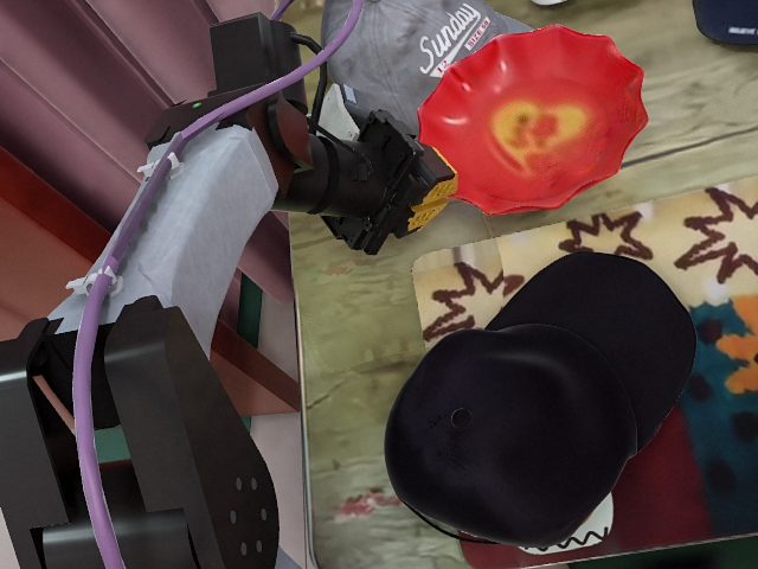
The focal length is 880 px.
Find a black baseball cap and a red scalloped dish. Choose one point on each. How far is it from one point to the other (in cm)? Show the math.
Black baseball cap: at (601, 388), depth ≈ 69.0 cm
Red scalloped dish: at (569, 95), depth ≈ 76.8 cm
Difference in the image plane ≈ 24.6 cm
Depth difference = 76.8 - 69.0 = 7.8 cm
Distance = sqrt(difference in the image plane^2 + depth difference^2) = sqrt(24.6^2 + 7.8^2) = 25.8 cm
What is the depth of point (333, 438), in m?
0.799
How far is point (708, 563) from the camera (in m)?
0.711
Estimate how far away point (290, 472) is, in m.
1.331
